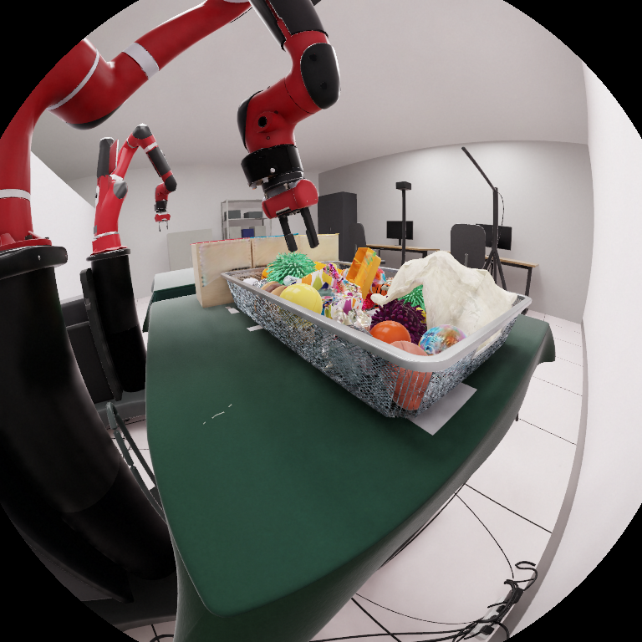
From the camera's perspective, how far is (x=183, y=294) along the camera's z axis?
87.0 centimetres

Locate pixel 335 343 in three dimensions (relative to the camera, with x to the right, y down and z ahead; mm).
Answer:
(13, 20, 225)

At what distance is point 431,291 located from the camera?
0.250m

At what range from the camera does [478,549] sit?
1.562ft

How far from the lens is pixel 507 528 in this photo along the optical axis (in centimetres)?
50.9

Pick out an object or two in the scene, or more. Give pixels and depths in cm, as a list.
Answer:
- wooden box (218, 291): 55.3 cm
- grey mesh bin (438, 402): 21.1 cm

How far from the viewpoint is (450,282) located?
0.275 m

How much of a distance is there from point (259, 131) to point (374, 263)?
0.303 m

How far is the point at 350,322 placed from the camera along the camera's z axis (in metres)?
0.278

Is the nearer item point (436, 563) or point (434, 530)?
point (436, 563)

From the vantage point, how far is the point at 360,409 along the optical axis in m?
0.212

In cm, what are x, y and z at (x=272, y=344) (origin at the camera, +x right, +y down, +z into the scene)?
(-6.7, 3.3, 34.8)

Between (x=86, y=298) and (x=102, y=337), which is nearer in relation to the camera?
(x=86, y=298)

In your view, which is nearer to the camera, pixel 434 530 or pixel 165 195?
pixel 434 530

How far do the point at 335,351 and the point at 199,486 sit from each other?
6.33 inches

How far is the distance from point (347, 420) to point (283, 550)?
4.71 inches

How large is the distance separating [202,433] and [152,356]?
0.647 ft

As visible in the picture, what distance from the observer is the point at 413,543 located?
1.857 feet
